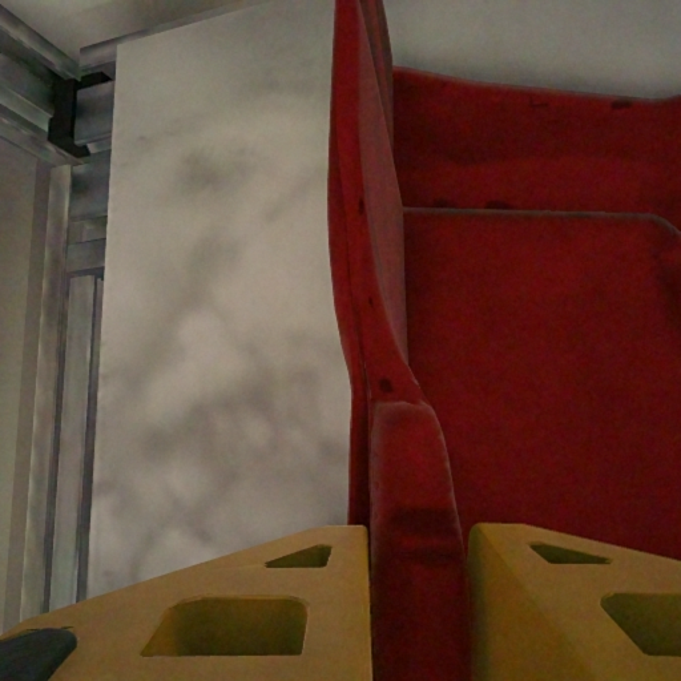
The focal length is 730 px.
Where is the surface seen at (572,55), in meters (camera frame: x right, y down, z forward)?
(0.059, -0.072, 0.184)

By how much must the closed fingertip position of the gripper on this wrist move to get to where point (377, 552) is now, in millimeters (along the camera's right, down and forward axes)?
(-5, -1, -6)

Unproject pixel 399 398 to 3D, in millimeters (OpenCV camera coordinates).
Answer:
(7, 7, 92)

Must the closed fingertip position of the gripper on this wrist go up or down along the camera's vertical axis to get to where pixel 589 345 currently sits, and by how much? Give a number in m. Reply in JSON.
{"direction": "up", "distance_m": 0.023}

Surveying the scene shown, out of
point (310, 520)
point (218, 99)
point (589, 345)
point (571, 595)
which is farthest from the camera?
point (218, 99)

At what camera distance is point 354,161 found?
0.356ft

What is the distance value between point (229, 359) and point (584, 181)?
10.4 centimetres

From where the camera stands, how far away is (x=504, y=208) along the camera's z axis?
0.17 metres

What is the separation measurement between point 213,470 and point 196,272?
0.06 meters

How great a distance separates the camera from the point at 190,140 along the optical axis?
0.22 m

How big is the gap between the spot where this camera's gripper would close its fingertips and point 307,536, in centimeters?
1.8

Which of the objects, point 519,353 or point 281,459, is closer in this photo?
point 519,353

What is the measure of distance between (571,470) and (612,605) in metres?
0.10

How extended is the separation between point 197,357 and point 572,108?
0.390 ft

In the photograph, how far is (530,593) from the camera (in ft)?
0.18

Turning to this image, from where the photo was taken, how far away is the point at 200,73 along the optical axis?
22.8cm

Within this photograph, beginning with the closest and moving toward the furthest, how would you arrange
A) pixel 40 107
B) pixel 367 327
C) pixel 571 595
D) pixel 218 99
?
pixel 571 595 → pixel 367 327 → pixel 218 99 → pixel 40 107

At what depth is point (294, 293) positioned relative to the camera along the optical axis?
201 millimetres

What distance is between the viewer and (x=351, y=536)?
2.77 inches

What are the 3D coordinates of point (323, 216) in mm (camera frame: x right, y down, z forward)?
(-5, -35, 202)

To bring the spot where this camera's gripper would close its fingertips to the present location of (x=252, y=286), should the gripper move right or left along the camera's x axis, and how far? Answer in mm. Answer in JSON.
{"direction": "left", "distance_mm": 34}

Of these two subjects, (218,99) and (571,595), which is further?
(218,99)

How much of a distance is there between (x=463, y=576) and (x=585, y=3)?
164 mm

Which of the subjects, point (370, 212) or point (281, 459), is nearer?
point (370, 212)

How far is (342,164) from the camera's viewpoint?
0.11 meters

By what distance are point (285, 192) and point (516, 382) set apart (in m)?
0.09

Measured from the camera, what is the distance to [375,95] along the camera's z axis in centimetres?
13.2
